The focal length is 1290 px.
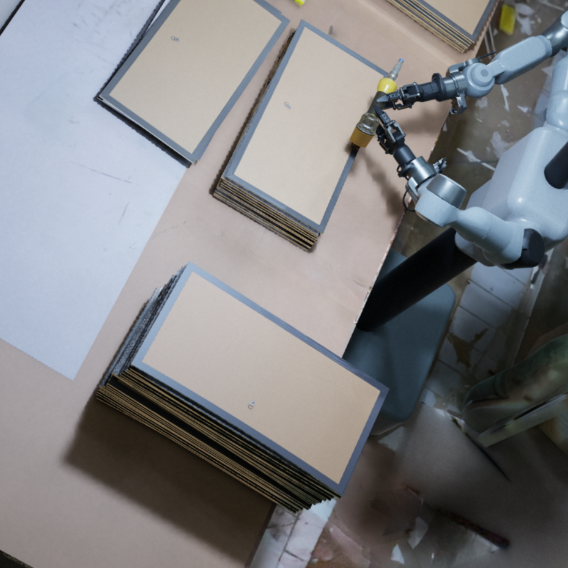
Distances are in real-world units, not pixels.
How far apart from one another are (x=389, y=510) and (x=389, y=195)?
4.089 feet

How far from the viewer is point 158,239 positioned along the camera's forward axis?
3.349 m

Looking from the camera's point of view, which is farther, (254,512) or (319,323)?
(319,323)

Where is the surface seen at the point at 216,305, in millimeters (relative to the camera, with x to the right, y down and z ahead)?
(-159, 50, 3030)

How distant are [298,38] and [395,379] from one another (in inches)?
49.18

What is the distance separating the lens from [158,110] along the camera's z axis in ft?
11.270

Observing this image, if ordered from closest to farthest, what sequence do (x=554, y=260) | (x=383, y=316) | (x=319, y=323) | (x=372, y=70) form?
(x=319, y=323) < (x=372, y=70) < (x=383, y=316) < (x=554, y=260)

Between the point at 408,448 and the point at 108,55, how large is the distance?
182.2cm

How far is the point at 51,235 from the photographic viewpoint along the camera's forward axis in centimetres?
323.3

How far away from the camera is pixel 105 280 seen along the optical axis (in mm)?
3251

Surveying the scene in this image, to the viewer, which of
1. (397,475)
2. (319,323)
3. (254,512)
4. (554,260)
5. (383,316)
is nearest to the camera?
(254,512)

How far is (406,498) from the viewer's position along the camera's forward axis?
4444mm

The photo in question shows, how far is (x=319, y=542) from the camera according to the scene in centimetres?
425.9

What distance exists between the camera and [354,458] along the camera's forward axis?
9.989ft

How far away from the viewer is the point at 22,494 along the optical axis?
2.987m

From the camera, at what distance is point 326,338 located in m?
3.452

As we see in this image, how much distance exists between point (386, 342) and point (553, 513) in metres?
0.956

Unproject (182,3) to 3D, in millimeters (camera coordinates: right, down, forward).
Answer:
(-282, -778, 3583)

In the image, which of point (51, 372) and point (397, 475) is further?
point (397, 475)

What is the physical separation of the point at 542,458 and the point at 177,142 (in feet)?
6.754

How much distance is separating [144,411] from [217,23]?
3.825 feet

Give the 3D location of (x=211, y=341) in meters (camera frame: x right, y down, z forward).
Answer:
(-0.167, 0.133, 2.994)

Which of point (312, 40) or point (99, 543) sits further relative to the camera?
point (312, 40)
